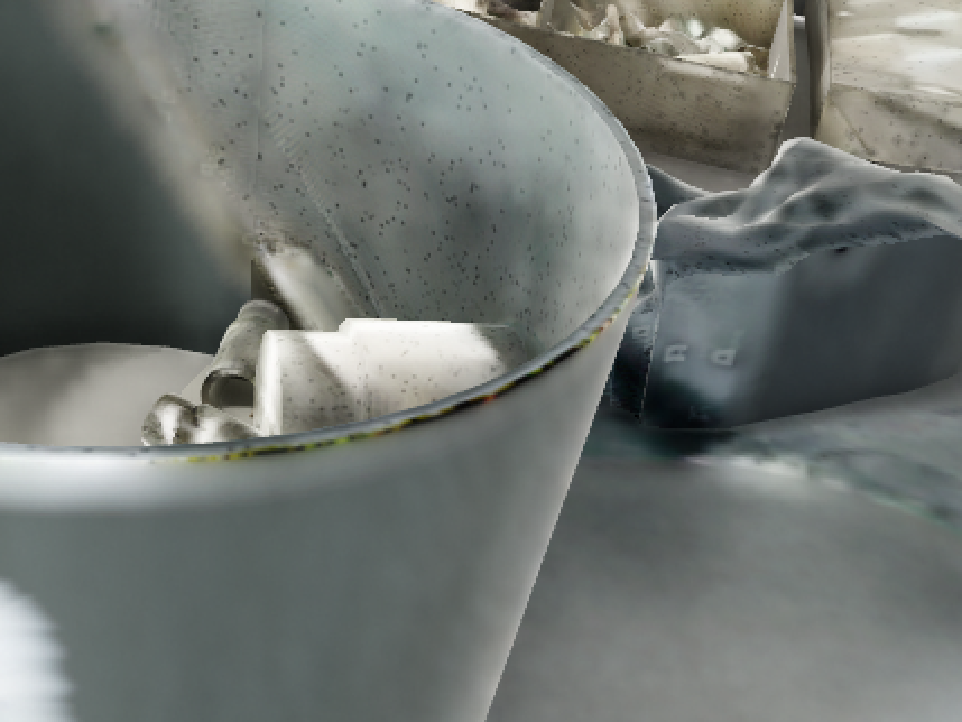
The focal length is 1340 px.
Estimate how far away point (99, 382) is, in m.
0.286
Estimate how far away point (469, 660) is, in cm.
23.4
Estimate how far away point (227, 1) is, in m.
0.277
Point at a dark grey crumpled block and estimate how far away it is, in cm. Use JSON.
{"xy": [828, 297], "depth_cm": 38.7}
